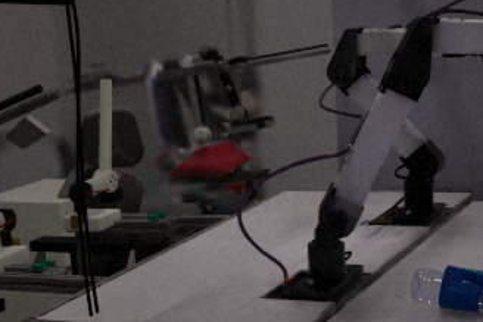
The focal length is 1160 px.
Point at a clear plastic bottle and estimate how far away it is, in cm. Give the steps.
Position in the image: (452, 288)
Edge pixels: (465, 311), (472, 269)
Span in pixels = √((472 - 465)² + (311 - 269)²) = 43 px
True span ≈ 6.8 cm
Depth = focal length · true span / span in pixels = 1160 · 6.8 / 43 = 183.4 cm
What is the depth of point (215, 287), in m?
2.012
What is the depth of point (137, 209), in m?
3.732
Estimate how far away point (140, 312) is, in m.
1.884
